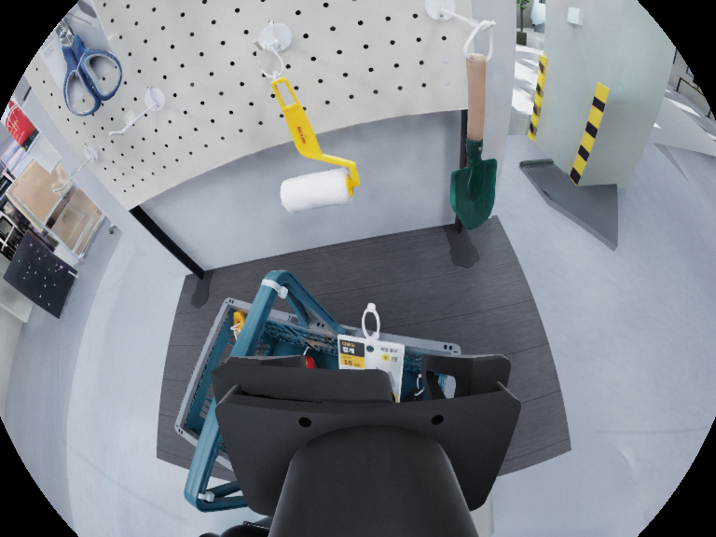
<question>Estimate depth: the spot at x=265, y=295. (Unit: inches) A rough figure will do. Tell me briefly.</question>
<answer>Approximately 7 inches.</answer>
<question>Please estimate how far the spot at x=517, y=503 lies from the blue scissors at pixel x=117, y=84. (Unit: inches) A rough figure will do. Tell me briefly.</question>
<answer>Roughly 64 inches.</answer>
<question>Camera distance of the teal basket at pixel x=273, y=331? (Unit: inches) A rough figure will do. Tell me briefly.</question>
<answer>Estimated at 15 inches.</answer>
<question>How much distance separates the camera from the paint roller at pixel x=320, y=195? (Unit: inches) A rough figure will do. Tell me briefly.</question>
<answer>The camera is 11 inches from the paint roller at pixel x=320, y=195.</answer>
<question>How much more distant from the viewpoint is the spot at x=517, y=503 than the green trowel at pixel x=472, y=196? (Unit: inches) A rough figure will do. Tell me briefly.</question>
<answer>It's 16 inches farther away.</answer>
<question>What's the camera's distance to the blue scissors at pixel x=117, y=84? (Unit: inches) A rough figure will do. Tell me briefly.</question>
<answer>Roughly 5 inches from the viewpoint.</answer>
